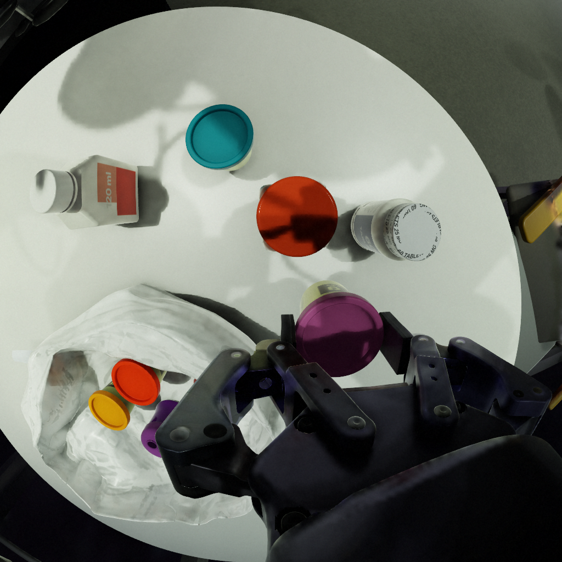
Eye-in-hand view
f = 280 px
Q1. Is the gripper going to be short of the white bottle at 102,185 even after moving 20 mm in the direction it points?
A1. Yep.

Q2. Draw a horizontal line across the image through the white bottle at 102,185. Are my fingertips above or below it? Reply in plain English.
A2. In the image, the fingertips are below the white bottle at 102,185.

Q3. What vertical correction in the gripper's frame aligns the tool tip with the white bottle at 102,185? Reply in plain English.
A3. You'd move 94 mm up.

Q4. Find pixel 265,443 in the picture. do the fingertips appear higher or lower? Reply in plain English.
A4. In the picture, the fingertips appear higher than pixel 265,443.

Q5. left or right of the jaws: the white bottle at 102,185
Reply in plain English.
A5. Left for the white bottle at 102,185.

